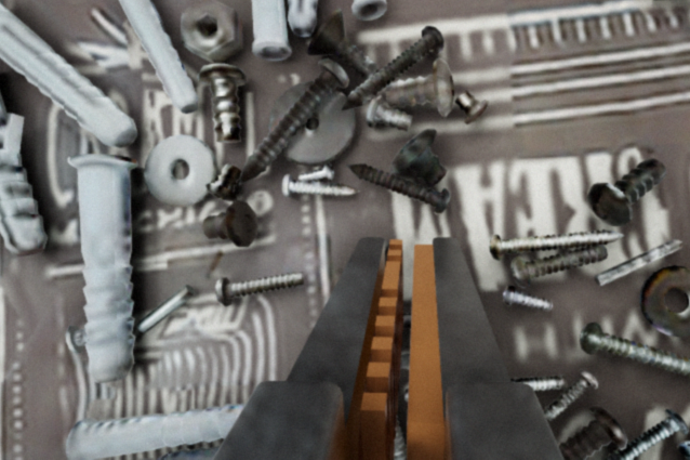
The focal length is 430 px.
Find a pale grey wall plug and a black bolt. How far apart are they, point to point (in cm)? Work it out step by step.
Pale grey wall plug: at (115, 288), depth ≈ 7.5 cm
Black bolt: at (619, 213), depth ≈ 7.4 cm
Offset in the image plane ≈ 8.8 cm
Depth offset = 7.5 - 7.4 = 0.1 cm
Distance = √(offset in the image plane² + depth offset²) = √(8.8² + 0.1²) = 8.8 cm
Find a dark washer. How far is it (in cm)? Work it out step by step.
Position in the image: (655, 318)
Edge pixels: (664, 334), (686, 267)
Size in the image = √((686 - 664)² + (334 - 267)²) = 71 px
True size ≈ 1.3 cm
Distance from the camera = focal length × true size / size in the image = 430 × 1.3 / 71 = 7.9 cm
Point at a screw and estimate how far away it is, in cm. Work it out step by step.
Position in the image: (587, 240)
Edge pixels: (489, 248), (614, 241)
Size in the image = √((614 - 489)² + (248 - 241)²) = 125 px
True size ≈ 2.3 cm
Distance from the camera = focal length × true size / size in the image = 430 × 2.3 / 125 = 7.9 cm
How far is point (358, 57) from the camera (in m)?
0.080
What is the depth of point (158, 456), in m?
0.080
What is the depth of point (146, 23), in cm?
8.1
